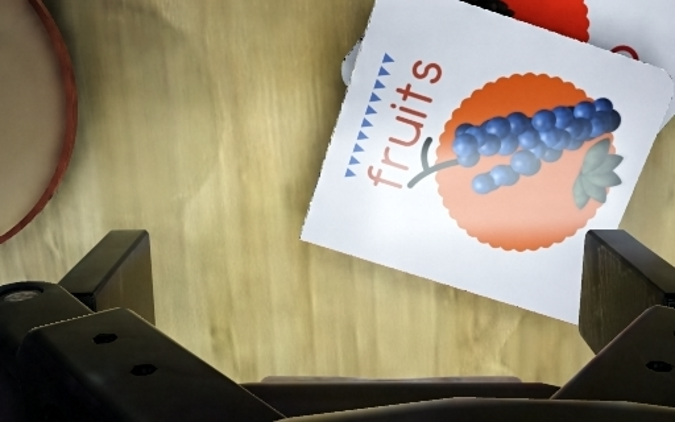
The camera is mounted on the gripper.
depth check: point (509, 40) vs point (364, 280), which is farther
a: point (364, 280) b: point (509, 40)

a: point (364, 280)

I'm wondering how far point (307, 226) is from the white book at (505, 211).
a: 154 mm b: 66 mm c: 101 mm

b: 66 mm

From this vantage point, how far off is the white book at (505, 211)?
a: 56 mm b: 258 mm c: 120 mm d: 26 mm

b: 258 mm

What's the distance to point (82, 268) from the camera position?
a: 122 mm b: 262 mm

a: 122 mm

